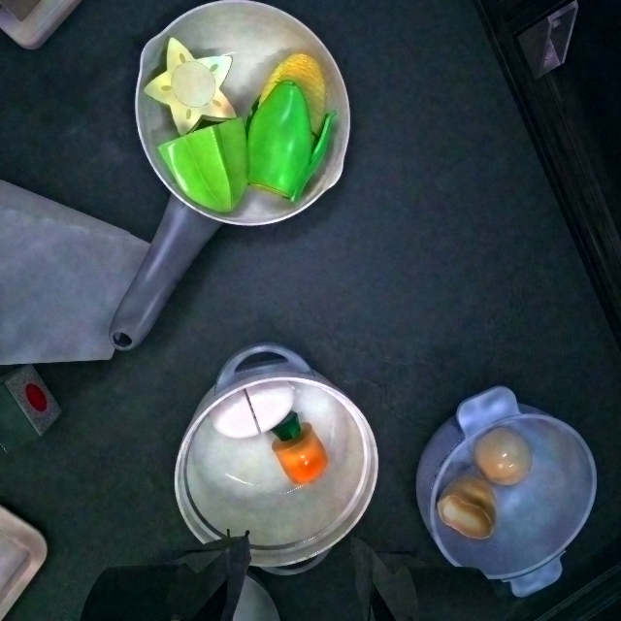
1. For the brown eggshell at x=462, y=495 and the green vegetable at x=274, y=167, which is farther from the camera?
brown eggshell
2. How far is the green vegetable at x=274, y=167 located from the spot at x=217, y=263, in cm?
7.7
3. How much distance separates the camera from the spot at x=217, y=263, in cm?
29.8
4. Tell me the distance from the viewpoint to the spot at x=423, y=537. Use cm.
36.3
